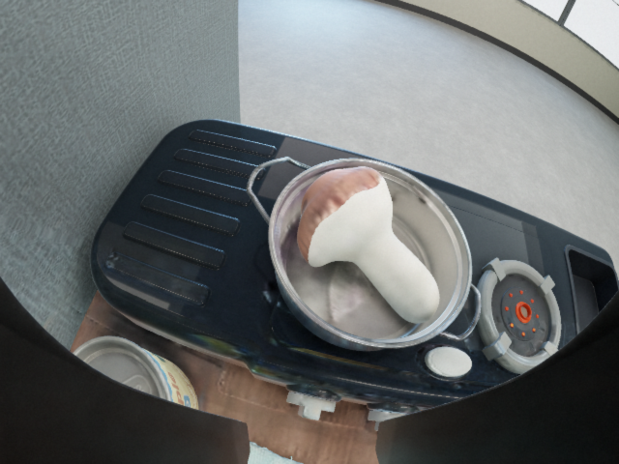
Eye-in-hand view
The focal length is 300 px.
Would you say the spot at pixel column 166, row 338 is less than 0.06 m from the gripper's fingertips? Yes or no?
No

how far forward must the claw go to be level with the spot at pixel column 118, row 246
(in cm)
The spot at pixel column 118, row 246: 9 cm.

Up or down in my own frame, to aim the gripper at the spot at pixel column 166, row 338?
In the gripper's frame, pointing straight at the spot at pixel column 166, row 338 requires the gripper to move down.

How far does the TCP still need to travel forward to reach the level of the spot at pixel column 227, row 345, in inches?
3 in or so.

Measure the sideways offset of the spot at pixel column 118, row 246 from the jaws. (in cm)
12 cm to the left to line up with the spot at pixel column 118, row 246.

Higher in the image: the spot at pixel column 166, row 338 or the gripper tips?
The spot at pixel column 166, row 338 is higher in the image.

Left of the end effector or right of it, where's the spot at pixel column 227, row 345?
It's left for the spot at pixel column 227, row 345.

